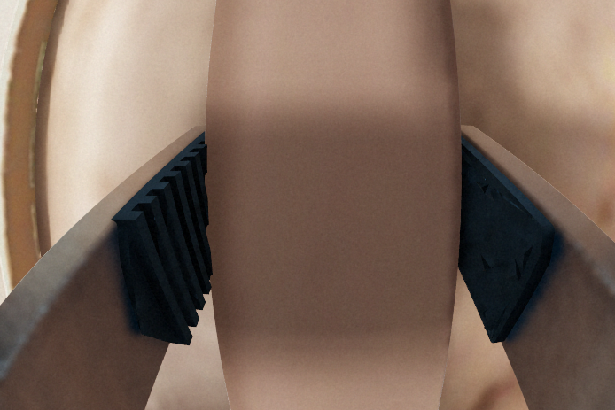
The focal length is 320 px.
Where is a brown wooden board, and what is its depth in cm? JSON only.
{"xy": [346, 34], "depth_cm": 5.4}
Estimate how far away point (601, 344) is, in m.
0.023
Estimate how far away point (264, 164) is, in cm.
5.6
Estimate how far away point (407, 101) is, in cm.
5.6
